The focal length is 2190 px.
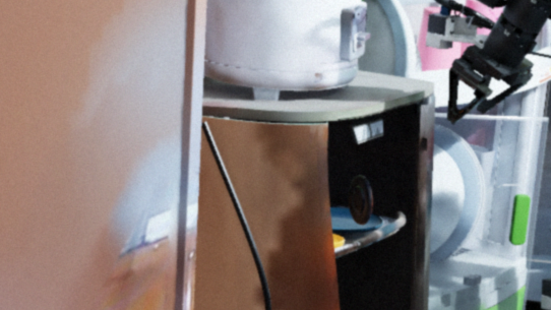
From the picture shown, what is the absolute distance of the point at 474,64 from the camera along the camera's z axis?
2.923 meters

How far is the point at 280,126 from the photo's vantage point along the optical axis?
282.7 cm

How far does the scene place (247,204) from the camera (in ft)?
9.360

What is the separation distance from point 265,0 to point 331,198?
0.499 meters

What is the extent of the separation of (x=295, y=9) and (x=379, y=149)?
1.361ft

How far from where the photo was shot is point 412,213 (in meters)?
3.210

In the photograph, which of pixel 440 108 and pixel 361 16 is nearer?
pixel 361 16

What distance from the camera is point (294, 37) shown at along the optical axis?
2.887 m

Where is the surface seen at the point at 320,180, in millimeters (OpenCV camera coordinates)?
(59, 33, 2846)

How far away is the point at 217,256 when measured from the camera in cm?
287.8

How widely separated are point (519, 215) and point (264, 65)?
62.2 centimetres

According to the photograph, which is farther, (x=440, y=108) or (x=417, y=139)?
(x=440, y=108)

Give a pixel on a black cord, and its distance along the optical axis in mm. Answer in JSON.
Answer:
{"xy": [230, 191], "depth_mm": 2811}

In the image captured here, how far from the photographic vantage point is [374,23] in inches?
128.62

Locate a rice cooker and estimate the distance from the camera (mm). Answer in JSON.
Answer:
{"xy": [276, 43], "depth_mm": 2887}

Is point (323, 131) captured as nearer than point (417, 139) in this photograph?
Yes

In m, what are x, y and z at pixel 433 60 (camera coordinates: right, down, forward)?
(0.246, -0.147, 3.404)

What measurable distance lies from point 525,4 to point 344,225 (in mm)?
442

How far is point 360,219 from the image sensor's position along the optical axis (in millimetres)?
3018
